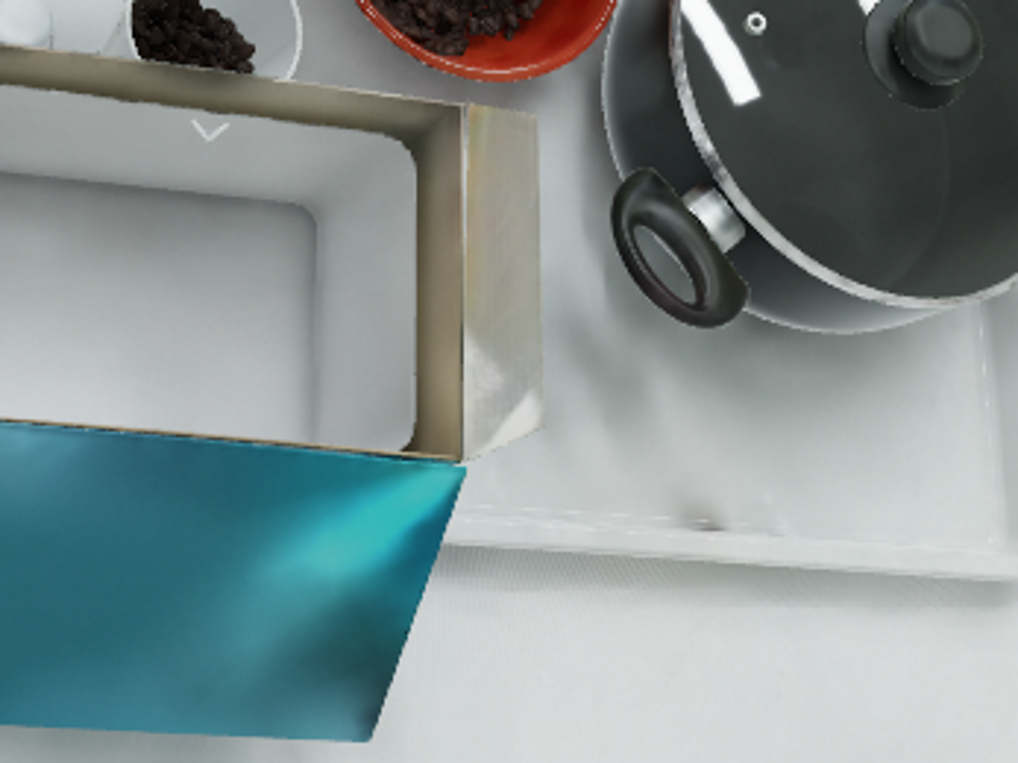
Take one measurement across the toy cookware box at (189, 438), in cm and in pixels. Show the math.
True span: about 28.1 cm
Edge pixels: (163, 732), (223, 70)
Span in pixels = sqrt((223 - 163)^2 + (732 - 70)^2) = 665 px
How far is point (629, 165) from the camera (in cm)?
118.6
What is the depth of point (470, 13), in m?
1.220
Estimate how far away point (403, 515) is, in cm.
97.4
